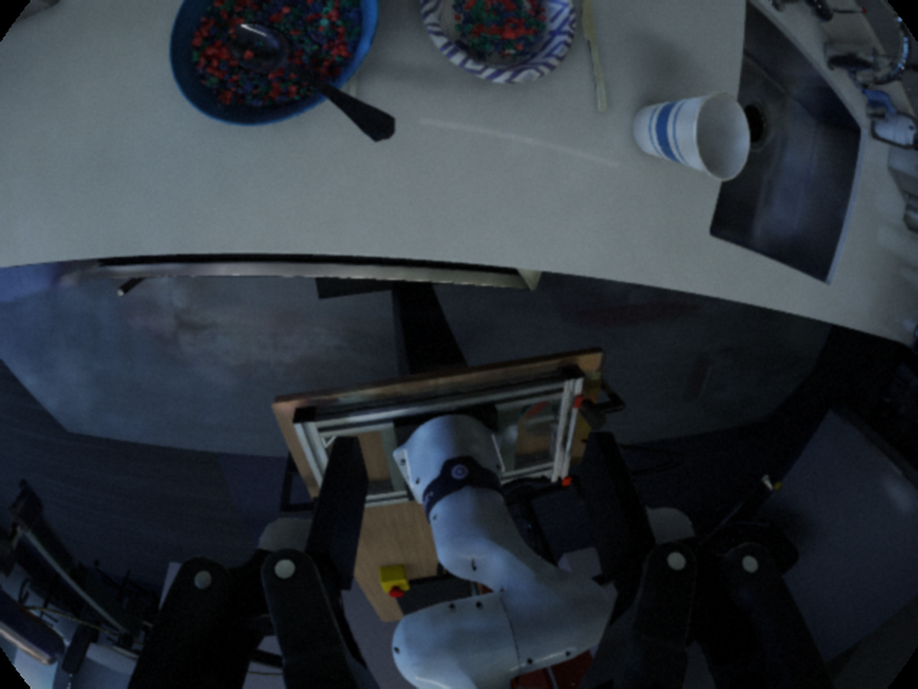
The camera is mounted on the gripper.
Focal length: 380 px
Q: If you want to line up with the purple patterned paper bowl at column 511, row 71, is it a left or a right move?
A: right
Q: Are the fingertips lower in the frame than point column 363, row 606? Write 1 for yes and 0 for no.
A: 0
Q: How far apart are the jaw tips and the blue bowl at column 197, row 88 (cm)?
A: 34.2
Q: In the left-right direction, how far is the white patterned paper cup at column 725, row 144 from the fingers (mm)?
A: 274 right
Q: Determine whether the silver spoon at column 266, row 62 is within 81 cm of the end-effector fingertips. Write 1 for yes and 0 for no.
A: 1
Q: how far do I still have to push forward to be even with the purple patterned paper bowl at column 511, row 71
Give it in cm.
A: 27.9
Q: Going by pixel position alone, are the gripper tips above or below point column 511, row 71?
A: below
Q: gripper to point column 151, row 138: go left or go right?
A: left
